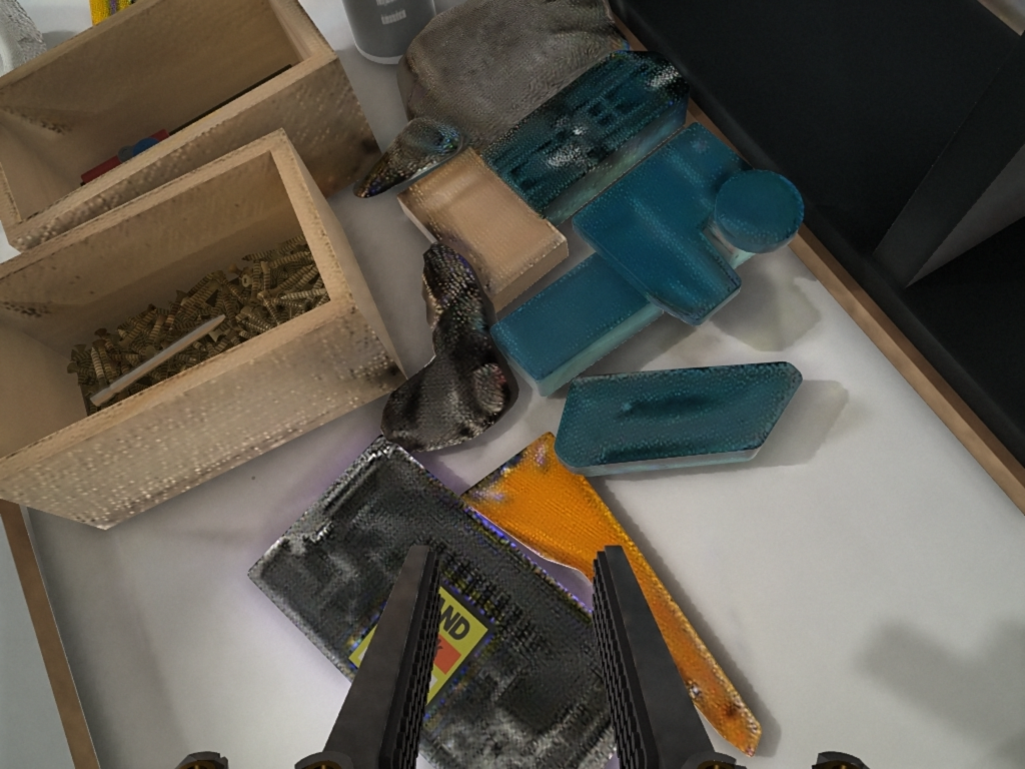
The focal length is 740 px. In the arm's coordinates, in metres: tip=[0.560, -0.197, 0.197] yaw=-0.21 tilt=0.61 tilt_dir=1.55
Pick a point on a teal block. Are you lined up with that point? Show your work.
Teal block: pixel (705, 423)
Going straight down, the gripper lands at: (556, 615)
Gap right in the picture ≈ 0.066 m
Gap up in the picture ≈ 0.078 m
Picture right, in the arm's axes = (cos(yaw), sin(yaw)) = (cos(-0.21), sin(-0.21)) = (0.978, -0.208)
Picture up, in the arm's axes = (-sin(yaw), cos(yaw)) = (0.208, 0.978)
Move = gap right * picture right + gap up * picture up = 0.066 * (0.978, -0.208) + 0.078 * (0.208, 0.978) = (0.081, 0.063) m
New position = tip + move = (0.560, -0.197) + (0.081, 0.063) = (0.641, -0.134) m
Length of the move = sqrt(0.081^2 + 0.063^2) = 0.103 m
Lined up (within 0.02 m)? 0.103 >= 0.02, so no
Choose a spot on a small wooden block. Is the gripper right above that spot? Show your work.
Small wooden block: pixel (475, 213)
Going straight down, the gripper lands at: (556, 615)
Gap right in the picture ≈ -0.037 m
Gap up in the picture ≈ 0.197 m
Picture right, in the arm's axes = (cos(yaw), sin(yaw)) = (cos(-0.21), sin(-0.21)) = (0.978, -0.208)
Picture up, in the arm's axes = (-sin(yaw), cos(yaw)) = (0.208, 0.978)
Move = gap right * picture right + gap up * picture up = -0.037 * (0.978, -0.208) + 0.197 * (0.208, 0.978) = (0.005, 0.200) m
New position = tip + move = (0.560, -0.197) + (0.005, 0.200) = (0.565, 0.003) m
Length of the move = sqrt(0.005^2 + 0.200^2) = 0.200 m
Lined up (within 0.02 m)? 0.200 >= 0.02, so no
